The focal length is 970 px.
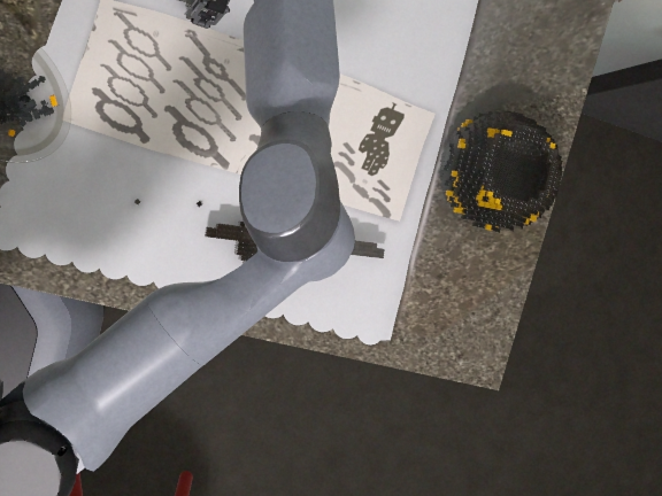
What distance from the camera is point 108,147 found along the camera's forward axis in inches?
53.77

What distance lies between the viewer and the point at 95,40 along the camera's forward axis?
1345 millimetres

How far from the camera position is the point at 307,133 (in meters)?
0.945

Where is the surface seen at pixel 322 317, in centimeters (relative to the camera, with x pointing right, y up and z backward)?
(-1.3, -10.4, -144.7)

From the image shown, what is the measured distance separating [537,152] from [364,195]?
275 millimetres

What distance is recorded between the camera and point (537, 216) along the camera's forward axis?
1.423 m

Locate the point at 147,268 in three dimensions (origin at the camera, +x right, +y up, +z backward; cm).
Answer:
(-26.4, -2.9, -138.6)

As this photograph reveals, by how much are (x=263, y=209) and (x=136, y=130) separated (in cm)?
53.9

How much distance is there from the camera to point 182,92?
4.535 feet

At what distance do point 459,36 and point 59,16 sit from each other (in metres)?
0.589

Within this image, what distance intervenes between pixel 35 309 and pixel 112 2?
2.261 feet

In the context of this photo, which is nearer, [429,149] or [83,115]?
[83,115]

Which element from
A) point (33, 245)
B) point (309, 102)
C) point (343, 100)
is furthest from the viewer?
point (343, 100)

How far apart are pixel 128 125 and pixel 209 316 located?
1.778ft

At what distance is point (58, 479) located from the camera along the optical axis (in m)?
0.896

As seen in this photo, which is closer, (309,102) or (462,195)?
(309,102)

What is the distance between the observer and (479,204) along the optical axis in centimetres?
139.3

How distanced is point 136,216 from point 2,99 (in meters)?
0.241

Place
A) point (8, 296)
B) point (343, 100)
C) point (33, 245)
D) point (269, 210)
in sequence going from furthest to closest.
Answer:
point (8, 296) > point (343, 100) > point (33, 245) > point (269, 210)

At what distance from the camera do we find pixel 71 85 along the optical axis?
4.431 feet

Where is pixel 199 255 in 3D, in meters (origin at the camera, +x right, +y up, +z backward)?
(-0.191, -0.011, -1.401)

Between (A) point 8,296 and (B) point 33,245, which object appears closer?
(B) point 33,245

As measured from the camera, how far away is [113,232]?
1373 millimetres
